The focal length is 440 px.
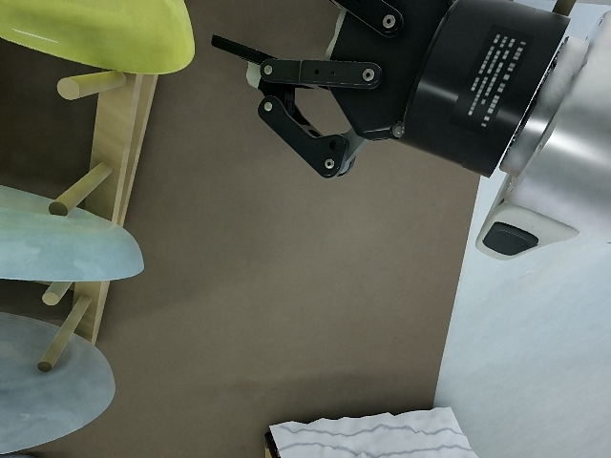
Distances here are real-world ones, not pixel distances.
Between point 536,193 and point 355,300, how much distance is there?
0.241 m

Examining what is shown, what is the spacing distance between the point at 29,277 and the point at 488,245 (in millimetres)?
221

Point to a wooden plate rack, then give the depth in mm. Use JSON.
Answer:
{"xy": [135, 102], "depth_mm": 253}

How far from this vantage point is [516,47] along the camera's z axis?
0.171m

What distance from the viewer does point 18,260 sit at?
149mm

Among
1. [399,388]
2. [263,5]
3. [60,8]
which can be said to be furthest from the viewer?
[399,388]

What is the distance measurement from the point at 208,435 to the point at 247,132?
307 millimetres

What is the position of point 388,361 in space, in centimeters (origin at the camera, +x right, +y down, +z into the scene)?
(8.2, 13.2, 43.4)

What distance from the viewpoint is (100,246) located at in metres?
0.184

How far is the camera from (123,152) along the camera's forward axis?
0.261m

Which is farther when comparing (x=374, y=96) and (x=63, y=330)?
(x=63, y=330)

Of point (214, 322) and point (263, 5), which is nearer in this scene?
point (263, 5)

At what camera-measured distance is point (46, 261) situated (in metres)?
0.157

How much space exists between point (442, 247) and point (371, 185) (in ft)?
0.310

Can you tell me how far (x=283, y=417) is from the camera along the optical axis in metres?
0.444

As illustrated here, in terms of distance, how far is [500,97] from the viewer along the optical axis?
17.3cm

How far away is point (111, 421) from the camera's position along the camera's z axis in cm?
41.5

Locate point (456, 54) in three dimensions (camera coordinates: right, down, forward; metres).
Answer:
(0.062, -0.071, 0.177)
